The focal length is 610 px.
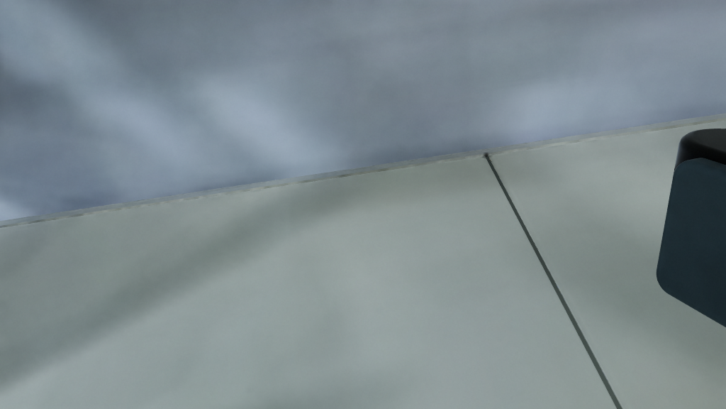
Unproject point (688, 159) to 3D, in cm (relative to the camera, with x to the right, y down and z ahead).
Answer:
(4.8, -0.7, 9.0)

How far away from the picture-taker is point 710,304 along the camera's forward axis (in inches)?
3.40

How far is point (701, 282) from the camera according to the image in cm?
8.7

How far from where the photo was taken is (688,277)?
0.09m

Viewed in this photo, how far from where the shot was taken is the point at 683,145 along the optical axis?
9.1 centimetres

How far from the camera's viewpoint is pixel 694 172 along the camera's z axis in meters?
0.09

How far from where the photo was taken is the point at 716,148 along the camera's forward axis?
0.09 meters

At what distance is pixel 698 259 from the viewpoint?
0.285ft

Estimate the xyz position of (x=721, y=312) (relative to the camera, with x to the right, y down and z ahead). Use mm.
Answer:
(50, 15, 85)

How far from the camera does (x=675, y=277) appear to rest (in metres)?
0.09

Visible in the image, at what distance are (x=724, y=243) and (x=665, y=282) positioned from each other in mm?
13

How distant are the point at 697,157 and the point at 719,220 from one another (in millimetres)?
11

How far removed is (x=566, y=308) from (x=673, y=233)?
46.2 centimetres

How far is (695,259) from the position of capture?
0.09 meters

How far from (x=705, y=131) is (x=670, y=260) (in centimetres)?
2.1

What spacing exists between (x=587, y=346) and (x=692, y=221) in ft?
1.45

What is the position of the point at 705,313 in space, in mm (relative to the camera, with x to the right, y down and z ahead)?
(49, 16, 87)
